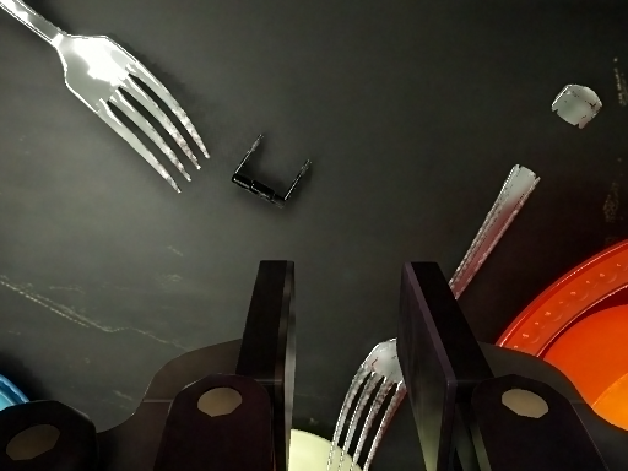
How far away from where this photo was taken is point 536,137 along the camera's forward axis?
202mm

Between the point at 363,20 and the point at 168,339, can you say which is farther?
the point at 168,339

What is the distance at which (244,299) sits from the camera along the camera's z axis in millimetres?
220

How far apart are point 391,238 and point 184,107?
9.8cm

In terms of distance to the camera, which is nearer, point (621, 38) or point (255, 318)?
point (255, 318)

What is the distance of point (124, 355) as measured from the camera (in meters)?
0.226

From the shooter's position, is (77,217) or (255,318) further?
(77,217)

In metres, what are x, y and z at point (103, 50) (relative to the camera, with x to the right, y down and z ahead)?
(-0.075, -0.066, 0.183)

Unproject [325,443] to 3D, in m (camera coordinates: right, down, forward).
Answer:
(0.005, 0.096, 0.236)

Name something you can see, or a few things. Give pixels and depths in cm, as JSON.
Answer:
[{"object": "fork", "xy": [85, 74], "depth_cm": 18.6}, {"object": "black binder clip", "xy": [268, 195], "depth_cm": 19.6}]

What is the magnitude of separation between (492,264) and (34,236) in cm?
19.0

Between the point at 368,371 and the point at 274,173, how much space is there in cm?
9.8

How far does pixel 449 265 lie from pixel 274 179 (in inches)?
3.26

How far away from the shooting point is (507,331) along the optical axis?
0.176m

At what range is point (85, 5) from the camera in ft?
0.594

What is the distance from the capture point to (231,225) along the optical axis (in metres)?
0.209

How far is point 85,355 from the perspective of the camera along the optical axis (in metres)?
0.226

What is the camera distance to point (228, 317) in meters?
0.222
